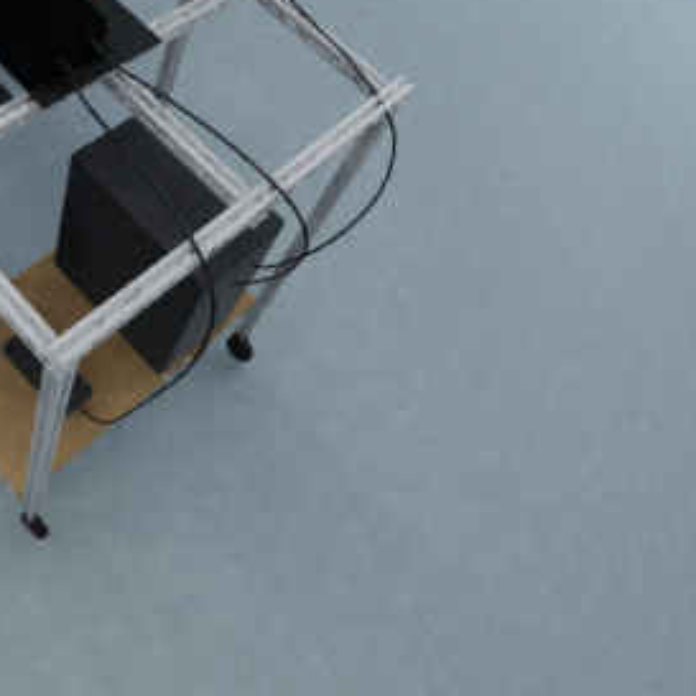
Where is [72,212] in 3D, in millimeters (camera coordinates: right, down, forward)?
(-378, -182, 1089)

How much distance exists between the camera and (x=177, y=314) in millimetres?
1075

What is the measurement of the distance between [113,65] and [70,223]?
0.445 metres

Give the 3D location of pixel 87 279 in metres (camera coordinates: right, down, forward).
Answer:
(-0.385, -0.098, 1.190)

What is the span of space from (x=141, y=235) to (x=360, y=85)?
1.088 feet

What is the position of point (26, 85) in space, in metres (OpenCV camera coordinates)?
(-0.286, -0.232, 0.677)

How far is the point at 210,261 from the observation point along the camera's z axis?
1.008m

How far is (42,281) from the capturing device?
122.6 centimetres

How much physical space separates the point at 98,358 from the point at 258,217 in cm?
55.7

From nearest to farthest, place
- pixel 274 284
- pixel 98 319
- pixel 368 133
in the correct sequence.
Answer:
pixel 98 319
pixel 368 133
pixel 274 284

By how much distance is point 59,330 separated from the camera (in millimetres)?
1208

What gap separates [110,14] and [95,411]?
0.618 metres

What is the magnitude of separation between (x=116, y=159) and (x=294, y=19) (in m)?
0.300

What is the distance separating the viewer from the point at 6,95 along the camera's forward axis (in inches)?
58.19

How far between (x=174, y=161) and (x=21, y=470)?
1.595 ft

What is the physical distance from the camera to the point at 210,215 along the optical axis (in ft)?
3.393

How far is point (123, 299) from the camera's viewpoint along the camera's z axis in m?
0.662

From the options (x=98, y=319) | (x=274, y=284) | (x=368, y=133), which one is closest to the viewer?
(x=98, y=319)

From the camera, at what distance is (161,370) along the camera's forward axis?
1223 mm

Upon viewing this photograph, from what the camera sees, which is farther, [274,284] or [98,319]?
[274,284]

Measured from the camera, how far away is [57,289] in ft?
4.041

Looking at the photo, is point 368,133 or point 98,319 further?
point 368,133
